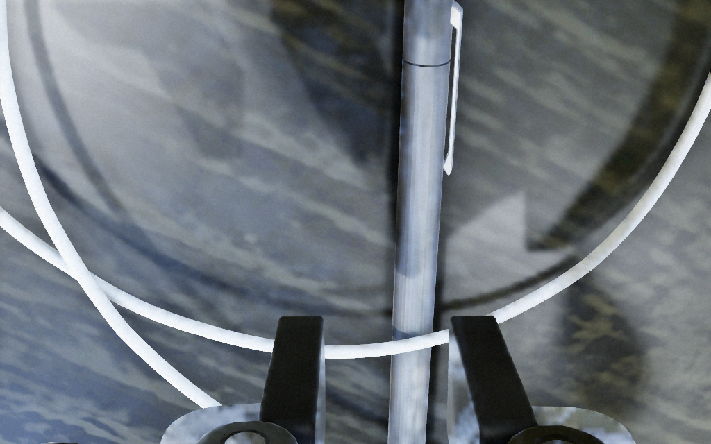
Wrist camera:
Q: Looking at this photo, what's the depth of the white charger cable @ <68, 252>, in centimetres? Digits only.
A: 16.1
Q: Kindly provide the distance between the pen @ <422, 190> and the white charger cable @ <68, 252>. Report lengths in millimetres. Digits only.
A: 69
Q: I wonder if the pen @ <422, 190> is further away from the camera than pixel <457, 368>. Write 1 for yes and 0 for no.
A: 1
